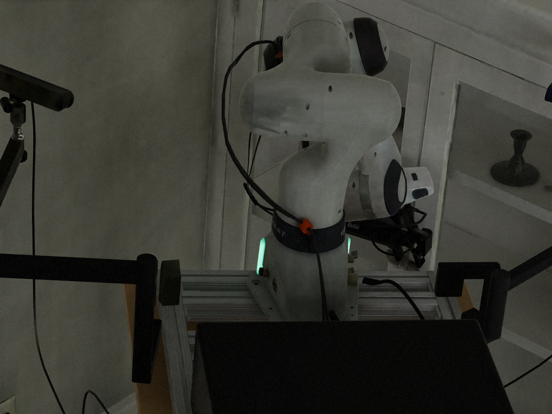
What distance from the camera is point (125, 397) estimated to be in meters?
4.710

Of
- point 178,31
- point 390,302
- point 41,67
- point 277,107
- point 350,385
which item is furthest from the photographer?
point 178,31

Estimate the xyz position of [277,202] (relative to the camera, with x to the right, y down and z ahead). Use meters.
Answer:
(0.002, -0.007, 3.511)

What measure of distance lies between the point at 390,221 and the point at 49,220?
0.672 metres

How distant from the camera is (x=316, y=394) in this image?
3.103m

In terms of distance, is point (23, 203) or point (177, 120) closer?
point (23, 203)

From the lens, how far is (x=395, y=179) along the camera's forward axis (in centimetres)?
401.0

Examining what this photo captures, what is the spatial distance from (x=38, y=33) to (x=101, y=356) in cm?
87.0

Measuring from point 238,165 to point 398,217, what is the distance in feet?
2.642

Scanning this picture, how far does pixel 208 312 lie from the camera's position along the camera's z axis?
357.6 cm

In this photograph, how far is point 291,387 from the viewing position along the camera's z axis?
10.212 ft

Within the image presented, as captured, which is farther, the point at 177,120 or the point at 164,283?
the point at 177,120

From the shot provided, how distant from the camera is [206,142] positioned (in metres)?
4.579

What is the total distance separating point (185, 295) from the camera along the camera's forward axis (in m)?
3.569

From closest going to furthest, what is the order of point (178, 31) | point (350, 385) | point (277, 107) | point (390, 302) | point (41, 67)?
point (350, 385) < point (277, 107) < point (390, 302) < point (41, 67) < point (178, 31)

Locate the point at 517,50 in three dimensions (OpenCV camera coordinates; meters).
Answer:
(0.441, -0.286, 3.965)

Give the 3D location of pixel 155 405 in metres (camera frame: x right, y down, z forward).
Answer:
(-0.186, 0.308, 3.360)

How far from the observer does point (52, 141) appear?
415.0 centimetres

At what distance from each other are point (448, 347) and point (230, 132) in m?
1.398

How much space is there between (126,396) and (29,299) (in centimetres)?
50.7

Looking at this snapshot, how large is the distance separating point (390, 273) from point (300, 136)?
1.273 feet

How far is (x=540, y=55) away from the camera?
3.934 metres

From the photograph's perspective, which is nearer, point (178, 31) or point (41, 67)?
point (41, 67)
